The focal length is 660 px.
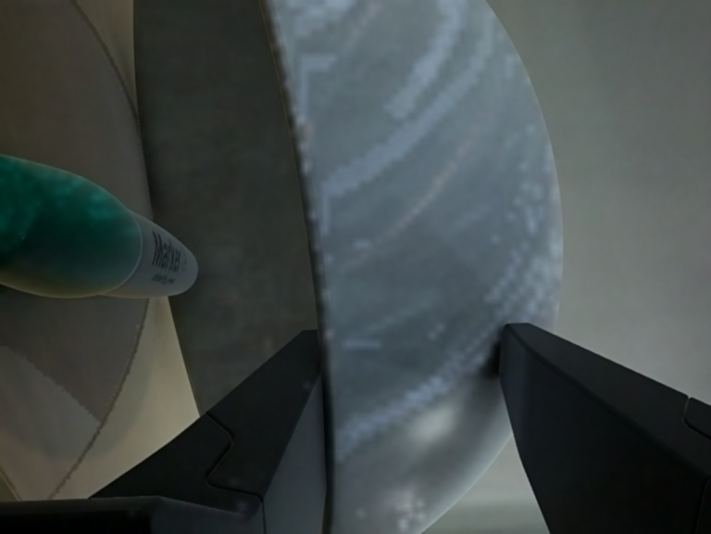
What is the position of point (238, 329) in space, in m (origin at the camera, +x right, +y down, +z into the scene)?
(-0.042, 0.022, 0.237)

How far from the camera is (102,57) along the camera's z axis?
0.614ft

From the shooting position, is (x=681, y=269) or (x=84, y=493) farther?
(x=681, y=269)

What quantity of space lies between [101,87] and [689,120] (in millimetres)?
715

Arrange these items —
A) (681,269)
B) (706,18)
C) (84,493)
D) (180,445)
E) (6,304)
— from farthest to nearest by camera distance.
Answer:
(681,269) → (706,18) → (84,493) → (6,304) → (180,445)

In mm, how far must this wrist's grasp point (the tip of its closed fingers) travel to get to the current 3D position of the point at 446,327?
14

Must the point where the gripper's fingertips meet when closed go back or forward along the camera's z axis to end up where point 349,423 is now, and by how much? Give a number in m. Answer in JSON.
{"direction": "back", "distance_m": 0.018}

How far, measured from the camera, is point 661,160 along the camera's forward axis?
770 millimetres

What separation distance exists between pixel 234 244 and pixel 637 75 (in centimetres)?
59.6

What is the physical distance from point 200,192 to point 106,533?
8.39 inches

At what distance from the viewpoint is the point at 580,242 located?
84.8 centimetres

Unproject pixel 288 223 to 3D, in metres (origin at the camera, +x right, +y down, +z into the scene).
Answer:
(-0.025, -0.016, 0.242)

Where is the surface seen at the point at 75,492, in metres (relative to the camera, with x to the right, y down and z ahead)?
(-0.064, 0.052, 0.151)

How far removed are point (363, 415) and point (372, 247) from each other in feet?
0.077

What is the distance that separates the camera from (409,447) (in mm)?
100

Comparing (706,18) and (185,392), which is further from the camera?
(706,18)

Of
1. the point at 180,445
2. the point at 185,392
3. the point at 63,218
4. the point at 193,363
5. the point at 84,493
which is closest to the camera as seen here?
the point at 180,445

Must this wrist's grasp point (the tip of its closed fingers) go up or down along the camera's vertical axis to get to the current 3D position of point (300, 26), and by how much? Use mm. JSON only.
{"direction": "up", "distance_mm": 46}

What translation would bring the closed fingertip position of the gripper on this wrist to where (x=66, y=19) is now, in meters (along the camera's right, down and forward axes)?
(-0.079, -0.075, 0.052)

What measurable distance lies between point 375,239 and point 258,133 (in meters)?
0.154

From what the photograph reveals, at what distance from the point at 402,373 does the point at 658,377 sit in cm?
109.4

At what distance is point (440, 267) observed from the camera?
94 millimetres

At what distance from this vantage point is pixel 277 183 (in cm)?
23.9

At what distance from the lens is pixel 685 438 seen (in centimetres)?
6.4

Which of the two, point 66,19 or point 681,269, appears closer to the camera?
point 66,19

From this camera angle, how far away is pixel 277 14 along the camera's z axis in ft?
0.280

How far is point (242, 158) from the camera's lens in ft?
0.771
